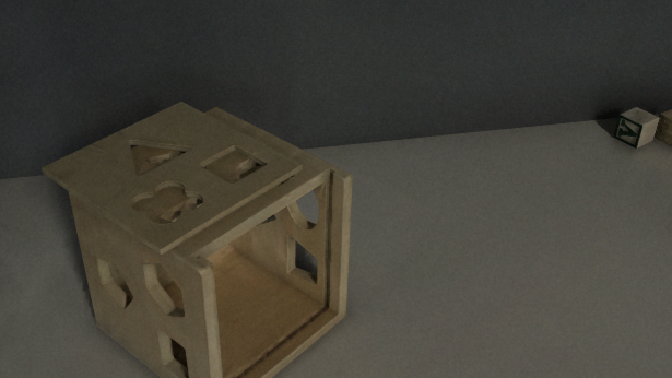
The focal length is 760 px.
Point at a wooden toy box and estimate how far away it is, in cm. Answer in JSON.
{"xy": [171, 310], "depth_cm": 50.5}
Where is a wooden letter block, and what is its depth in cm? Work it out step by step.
Pixel: (639, 126)
Opposite edges: (618, 118), (654, 136)
Apparent size = sqrt((654 - 618)^2 + (136 - 118)^2) = 40 px
Physical size ≈ 4.6 cm
Distance = focal length * physical size / apparent size = 760 * 4.6 / 40 = 87.4 cm
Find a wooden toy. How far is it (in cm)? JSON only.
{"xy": [209, 140], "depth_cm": 55.6}
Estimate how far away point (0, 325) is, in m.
0.601
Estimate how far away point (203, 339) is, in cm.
48.0
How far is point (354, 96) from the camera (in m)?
0.791
